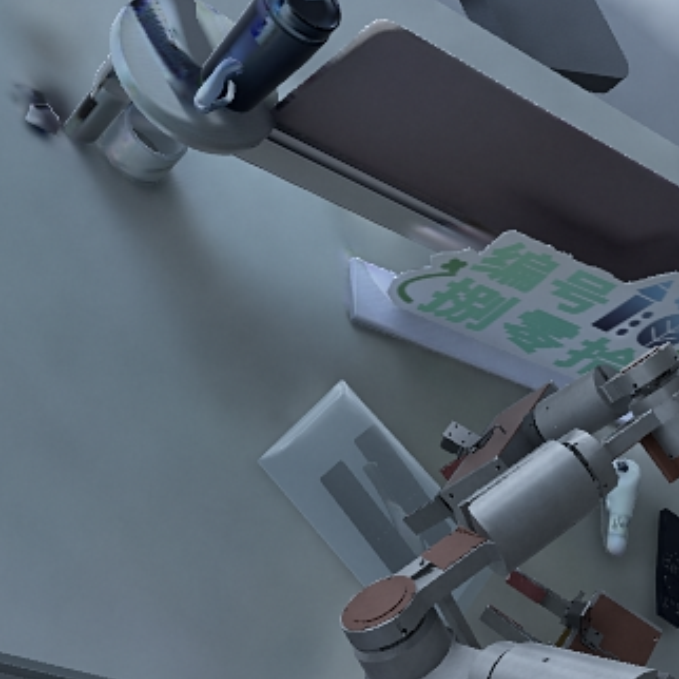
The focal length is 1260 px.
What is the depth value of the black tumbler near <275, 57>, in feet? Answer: 4.1 feet
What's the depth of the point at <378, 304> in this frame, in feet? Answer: 5.0 feet
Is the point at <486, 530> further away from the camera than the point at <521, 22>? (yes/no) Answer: No
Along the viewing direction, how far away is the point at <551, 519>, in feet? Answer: 3.5 feet
